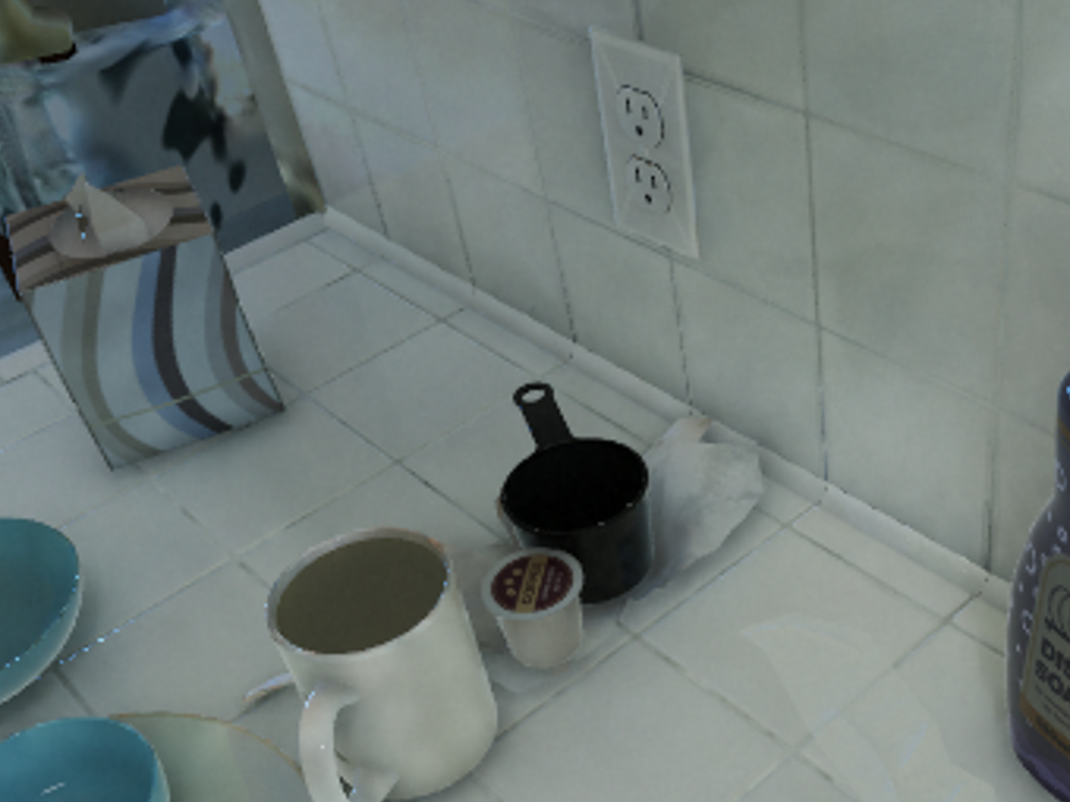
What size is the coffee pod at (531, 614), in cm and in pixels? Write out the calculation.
Real span ≈ 5.9 cm
Edge pixels: (531, 547), (531, 665)
Span in pixels = 665 - 547 = 118 px
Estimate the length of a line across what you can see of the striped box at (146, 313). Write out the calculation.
Real span ≈ 11.3 cm
Edge pixels: (47, 353), (232, 279)
Span in pixels = √((232 - 47)² + (353 - 279)²) = 199 px
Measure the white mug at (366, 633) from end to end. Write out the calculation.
Real span ≈ 12.5 cm
Edge pixels: (336, 535), (416, 795)
Span in pixels = √((416 - 336)² + (795 - 535)²) = 272 px
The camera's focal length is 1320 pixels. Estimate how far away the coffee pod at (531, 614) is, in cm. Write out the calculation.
Distance from the camera = focal length × real span / span in pixels = 1320 × 5.9 / 118 = 66.0 cm
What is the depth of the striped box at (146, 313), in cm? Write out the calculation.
Distance from the camera = focal length × real span / span in pixels = 1320 × 11.3 / 199 = 75.0 cm
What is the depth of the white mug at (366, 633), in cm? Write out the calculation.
Distance from the camera = focal length × real span / span in pixels = 1320 × 12.5 / 272 = 60.7 cm
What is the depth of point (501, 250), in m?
0.87
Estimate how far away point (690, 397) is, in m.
0.80
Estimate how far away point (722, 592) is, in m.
0.69
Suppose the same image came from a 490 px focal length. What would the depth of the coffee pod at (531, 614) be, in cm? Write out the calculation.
Distance from the camera = focal length × real span / span in pixels = 490 × 5.9 / 118 = 24.5 cm
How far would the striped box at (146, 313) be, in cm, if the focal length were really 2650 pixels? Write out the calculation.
Distance from the camera = focal length × real span / span in pixels = 2650 × 11.3 / 199 = 150.5 cm
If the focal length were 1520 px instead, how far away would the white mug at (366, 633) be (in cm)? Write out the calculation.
Distance from the camera = focal length × real span / span in pixels = 1520 × 12.5 / 272 = 69.9 cm
